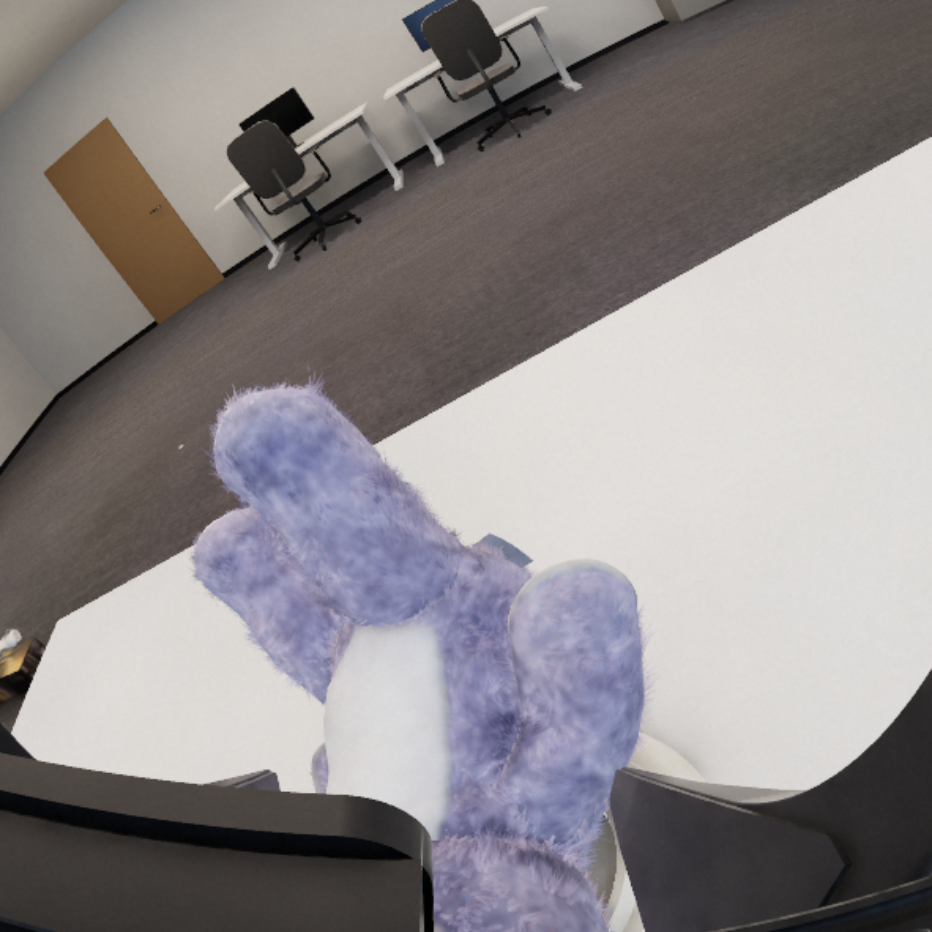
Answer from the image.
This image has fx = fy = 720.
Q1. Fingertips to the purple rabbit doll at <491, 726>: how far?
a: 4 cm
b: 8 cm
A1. b

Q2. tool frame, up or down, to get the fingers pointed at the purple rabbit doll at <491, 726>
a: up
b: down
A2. b

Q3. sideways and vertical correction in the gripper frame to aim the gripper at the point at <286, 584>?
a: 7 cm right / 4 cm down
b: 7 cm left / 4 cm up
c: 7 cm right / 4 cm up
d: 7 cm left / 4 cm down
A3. d

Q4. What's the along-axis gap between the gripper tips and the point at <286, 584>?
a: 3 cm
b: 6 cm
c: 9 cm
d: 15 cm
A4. d

